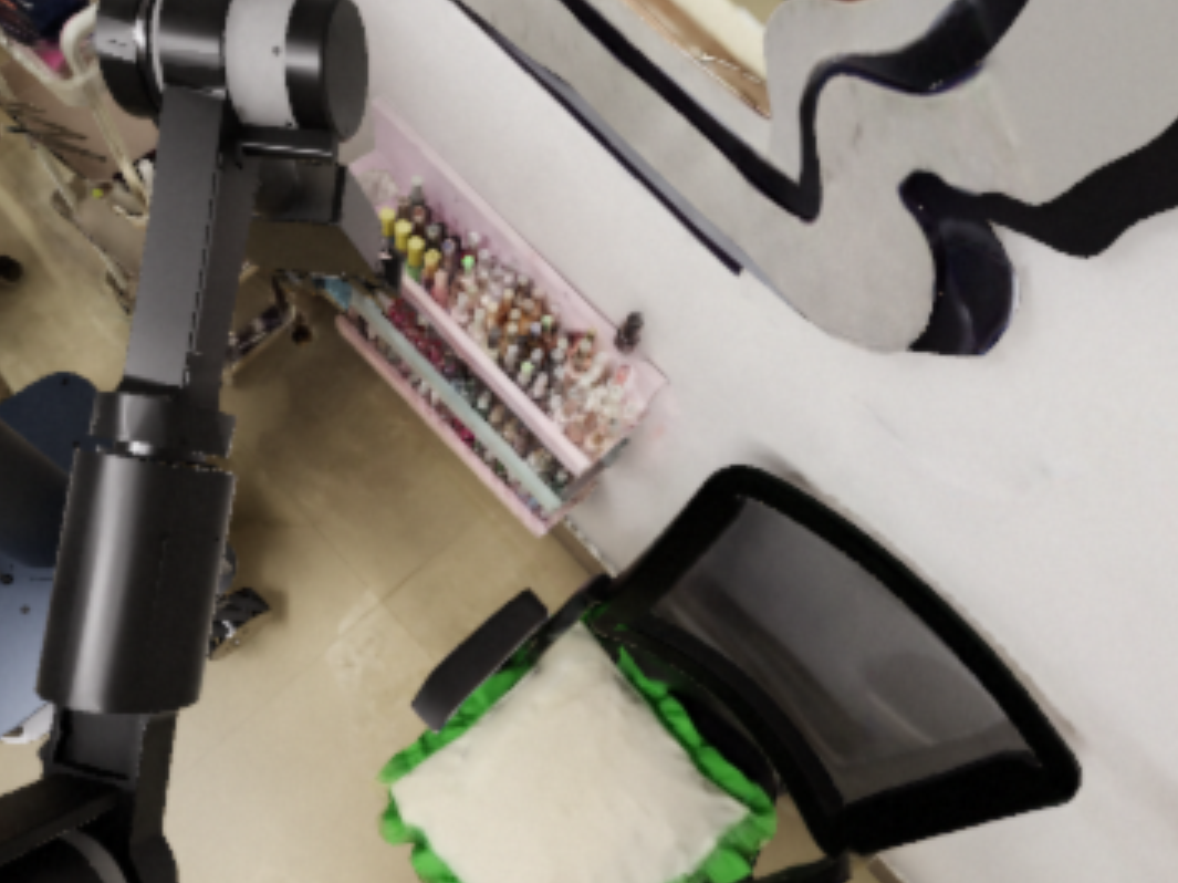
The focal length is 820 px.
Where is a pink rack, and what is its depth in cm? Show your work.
Pixel: (492, 230)
Endpoints: (374, 119), (653, 398)
Span in the image = √((653 − 374)² + (398 − 119)²) = 395 px
Actual span ≈ 54.7 cm
Distance = focal length × actual span ÷ span in the image = 820 × 54.7 ÷ 395 = 113.6 cm
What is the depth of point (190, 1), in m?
0.335
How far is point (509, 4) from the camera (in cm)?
73.1
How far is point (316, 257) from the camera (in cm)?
56.9
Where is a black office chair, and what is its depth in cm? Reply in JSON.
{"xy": [761, 609], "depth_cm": 100.5}
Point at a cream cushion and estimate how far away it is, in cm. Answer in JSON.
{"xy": [595, 874], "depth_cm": 110.0}
